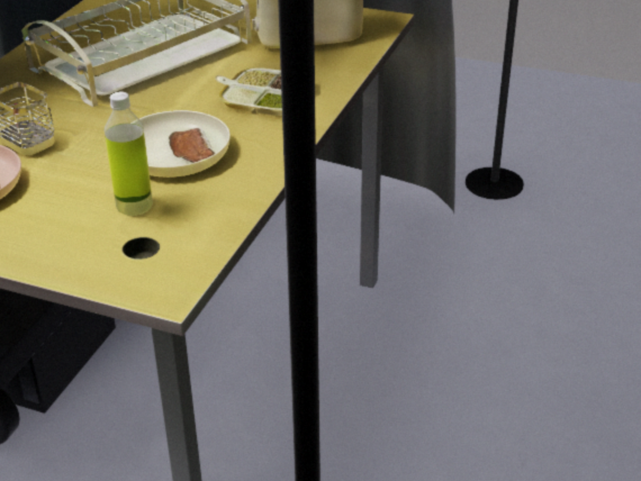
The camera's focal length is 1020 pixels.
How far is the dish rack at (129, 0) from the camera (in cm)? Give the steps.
Actual span ≈ 48.0 cm
Opposite edges: (35, 72), (249, 13)
Span in the image = √((249 - 35)² + (72 - 13)²) = 222 px
Distance from the camera = focal length · actual span / span in the image = 1020 · 48.0 / 222 = 220.5 cm
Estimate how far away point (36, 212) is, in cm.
175.7
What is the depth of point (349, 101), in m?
2.050
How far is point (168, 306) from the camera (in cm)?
153.8
